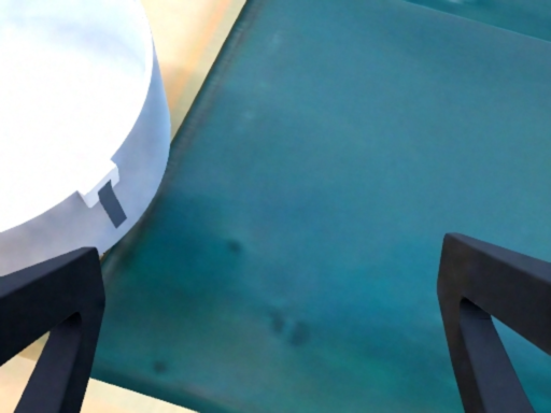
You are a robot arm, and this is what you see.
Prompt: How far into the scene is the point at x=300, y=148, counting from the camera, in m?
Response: 0.345

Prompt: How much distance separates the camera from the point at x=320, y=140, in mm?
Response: 348

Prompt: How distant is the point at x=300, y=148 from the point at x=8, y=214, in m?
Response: 0.163

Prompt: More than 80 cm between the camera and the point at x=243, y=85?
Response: no

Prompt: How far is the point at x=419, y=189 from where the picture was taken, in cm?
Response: 33.6

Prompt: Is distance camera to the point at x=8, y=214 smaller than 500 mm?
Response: yes

